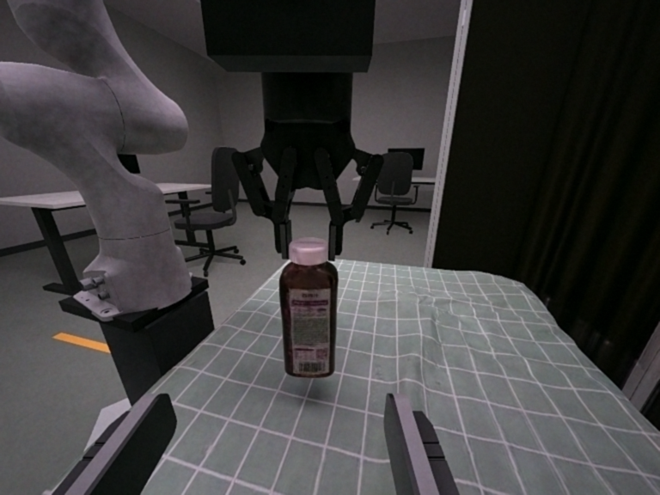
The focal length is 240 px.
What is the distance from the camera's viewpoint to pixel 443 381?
32.6cm

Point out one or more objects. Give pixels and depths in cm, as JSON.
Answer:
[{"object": "dark brown bottle", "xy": [311, 352], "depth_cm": 26.4}]

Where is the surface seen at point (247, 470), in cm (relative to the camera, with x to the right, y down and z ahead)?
(-8.0, 21.6, 23.2)

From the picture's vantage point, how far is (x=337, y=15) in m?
0.123

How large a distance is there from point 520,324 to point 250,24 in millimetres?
566

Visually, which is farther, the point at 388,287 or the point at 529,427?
the point at 388,287

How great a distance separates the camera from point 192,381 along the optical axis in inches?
12.60

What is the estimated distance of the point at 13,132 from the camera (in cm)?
30.1

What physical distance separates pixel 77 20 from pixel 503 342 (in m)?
0.805

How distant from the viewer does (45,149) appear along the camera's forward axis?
0.327 metres

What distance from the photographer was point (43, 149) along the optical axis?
12.81 inches

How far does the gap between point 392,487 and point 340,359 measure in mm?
160

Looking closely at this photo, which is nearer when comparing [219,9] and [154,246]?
[219,9]

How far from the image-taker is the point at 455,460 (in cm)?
24.0

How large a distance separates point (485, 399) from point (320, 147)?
0.360m

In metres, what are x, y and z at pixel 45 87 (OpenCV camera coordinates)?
(-0.362, -0.204, 0.304)

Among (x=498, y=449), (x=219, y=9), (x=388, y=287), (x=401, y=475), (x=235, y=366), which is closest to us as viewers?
(x=401, y=475)

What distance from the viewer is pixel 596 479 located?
226 mm
